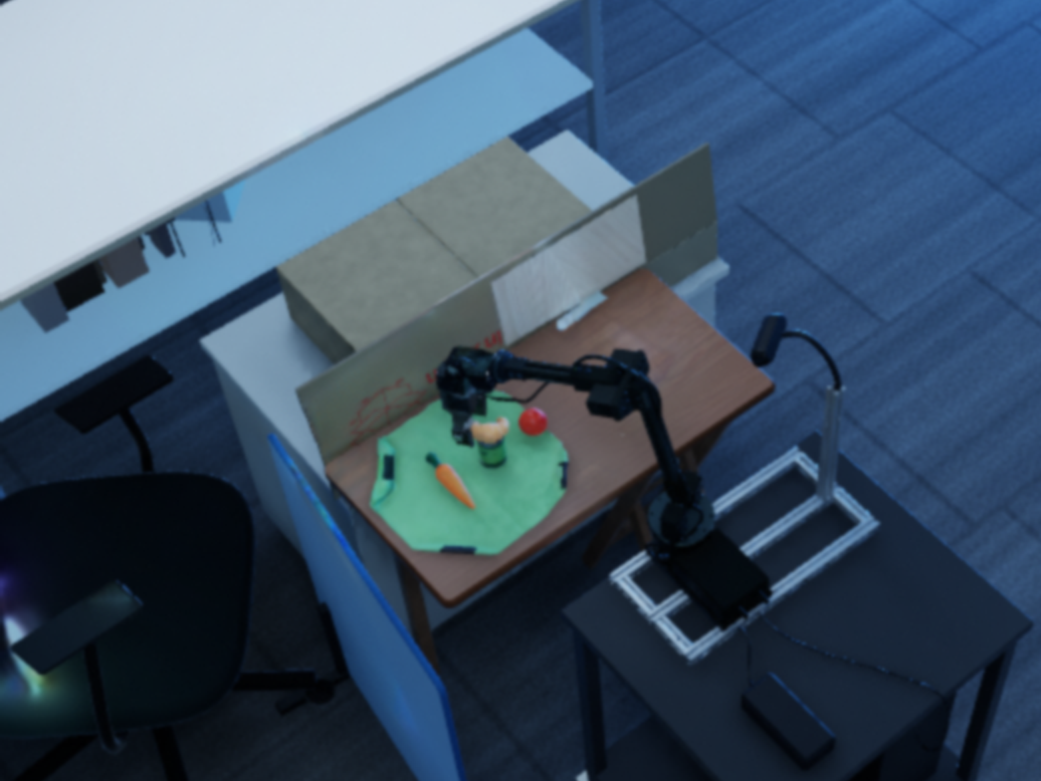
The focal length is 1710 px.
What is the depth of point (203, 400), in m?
3.702
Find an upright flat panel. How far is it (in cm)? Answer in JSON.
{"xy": [605, 245], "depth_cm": 288.6}
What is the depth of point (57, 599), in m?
2.874
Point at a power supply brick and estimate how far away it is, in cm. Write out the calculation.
Position in the image: (772, 701)
Edges: (753, 686), (822, 758)
Size in pixels = sqrt((822 - 753)^2 + (758 - 686)^2) = 100 px
True size: about 14.1 cm
Depth = focal length * true size / size in pixels = 1710 * 14.1 / 100 = 241.1 cm
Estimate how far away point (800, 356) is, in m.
3.747
